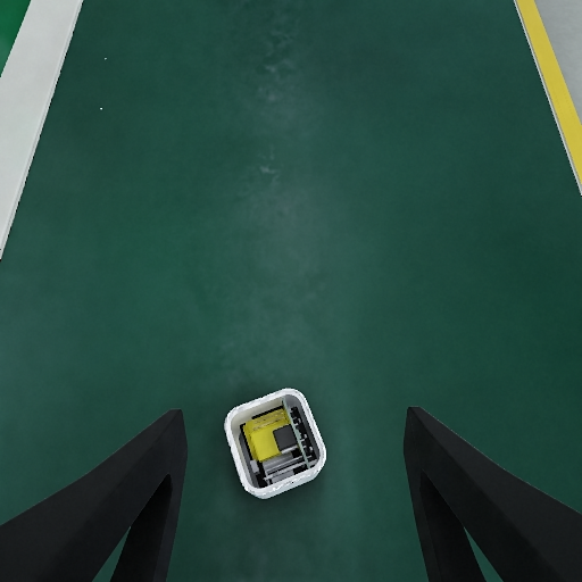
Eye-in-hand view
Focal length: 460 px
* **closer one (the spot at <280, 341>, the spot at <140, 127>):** The spot at <280, 341>
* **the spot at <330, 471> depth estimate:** 22 centimeters
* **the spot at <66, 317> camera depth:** 25 centimeters
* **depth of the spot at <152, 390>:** 23 centimeters
